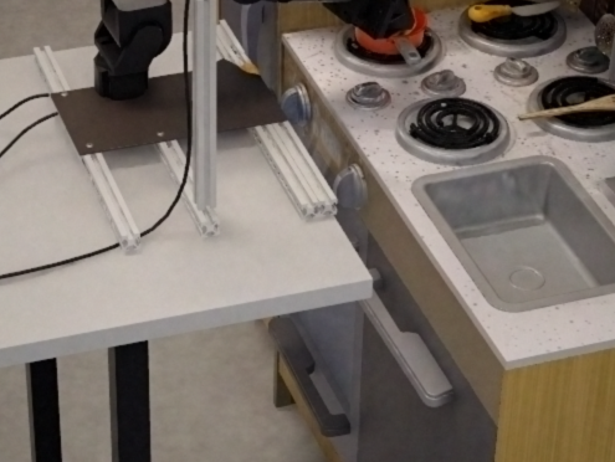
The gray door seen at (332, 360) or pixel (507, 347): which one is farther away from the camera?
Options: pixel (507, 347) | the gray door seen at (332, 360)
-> the gray door seen at (332, 360)
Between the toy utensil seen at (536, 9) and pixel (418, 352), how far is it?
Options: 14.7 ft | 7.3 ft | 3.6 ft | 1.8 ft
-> 1.8 ft
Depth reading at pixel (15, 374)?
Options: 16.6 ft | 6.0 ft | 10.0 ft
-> 10.0 ft
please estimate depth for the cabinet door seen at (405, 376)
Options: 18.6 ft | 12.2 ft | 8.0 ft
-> 8.0 ft
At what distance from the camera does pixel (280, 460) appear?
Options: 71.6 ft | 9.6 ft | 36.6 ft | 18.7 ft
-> 9.6 ft
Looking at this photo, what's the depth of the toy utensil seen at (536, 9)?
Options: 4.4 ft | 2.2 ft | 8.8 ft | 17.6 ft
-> 8.8 ft
